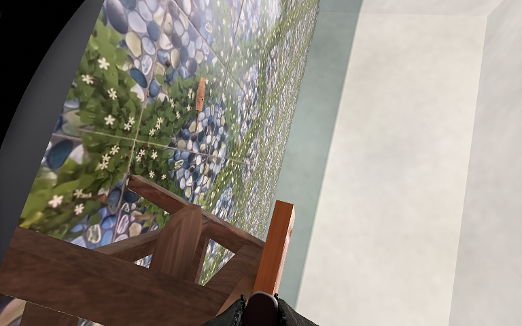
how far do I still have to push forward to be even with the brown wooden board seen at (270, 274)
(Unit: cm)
About 7.9cm

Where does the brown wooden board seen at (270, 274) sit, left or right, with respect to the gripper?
Right

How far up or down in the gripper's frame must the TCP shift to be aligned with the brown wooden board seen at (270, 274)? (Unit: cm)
Down by 2.1cm

